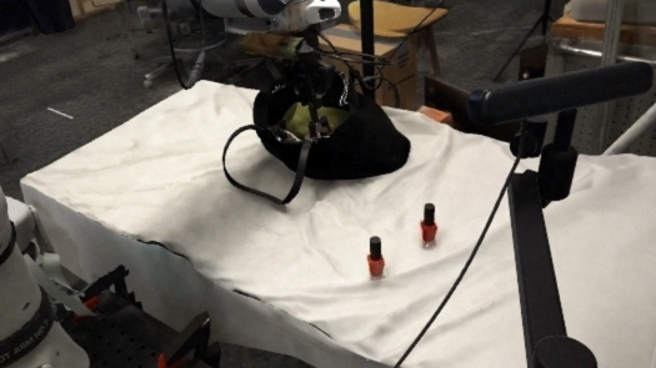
Compared with the black bag seen at (364, 136), is the spot at (118, 135) closer to the camera? -> no
Range to the orange red nail polish seen at (371, 265)? [centimetres] A rough figure will do. Don't use digits. -> eighty-one centimetres
I want to know how far the spot at (119, 238) is from the orange red nail polish seen at (371, 265). [centimetres] A rough figure will do. Don't use digits. -> fifty-one centimetres
